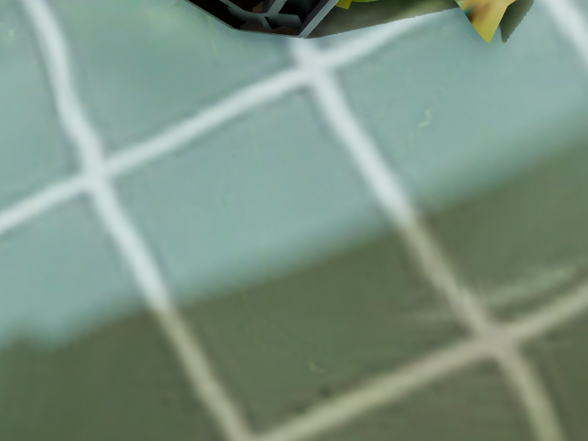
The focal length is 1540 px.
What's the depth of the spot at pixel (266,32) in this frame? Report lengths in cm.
About 26 centimetres.
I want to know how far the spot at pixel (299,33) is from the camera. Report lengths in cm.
About 25 centimetres.
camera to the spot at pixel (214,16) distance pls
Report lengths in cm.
About 25 centimetres.
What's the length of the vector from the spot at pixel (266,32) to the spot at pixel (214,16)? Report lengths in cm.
About 1 centimetre.
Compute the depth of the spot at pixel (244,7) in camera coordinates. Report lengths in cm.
About 25 centimetres.
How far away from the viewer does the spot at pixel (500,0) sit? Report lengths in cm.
About 25 centimetres.
